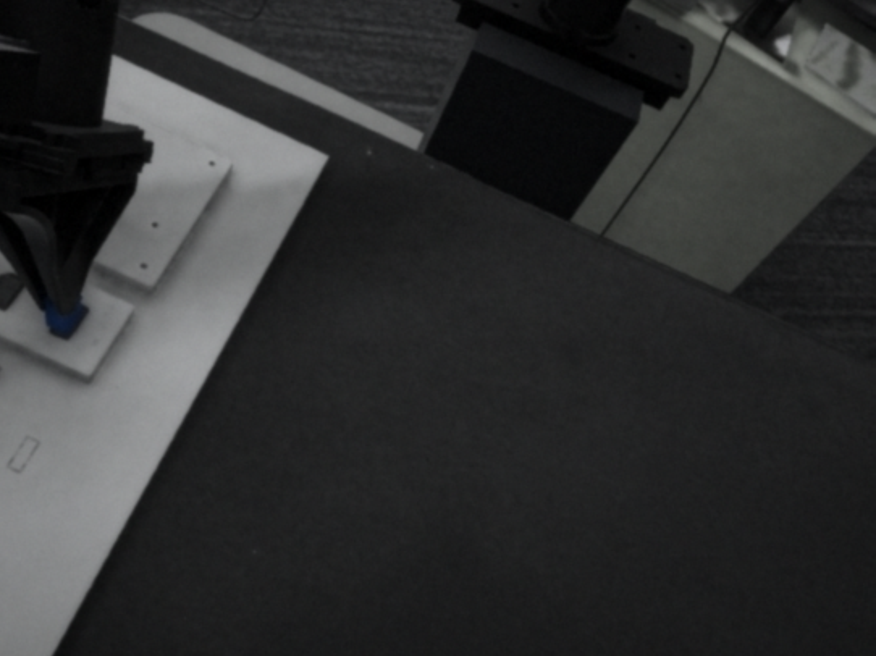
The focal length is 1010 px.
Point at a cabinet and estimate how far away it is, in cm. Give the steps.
Position in the image: (710, 207)
Edges: (693, 104), (830, 190)
Size in the image = √((830 - 693)² + (190 - 104)²) = 162 px
Physical size ≈ 21.8 cm
Distance = focal length × physical size / size in the image = 1010 × 21.8 / 162 = 135.9 cm
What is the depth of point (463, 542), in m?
0.53
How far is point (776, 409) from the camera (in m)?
0.64
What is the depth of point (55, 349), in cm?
50.9
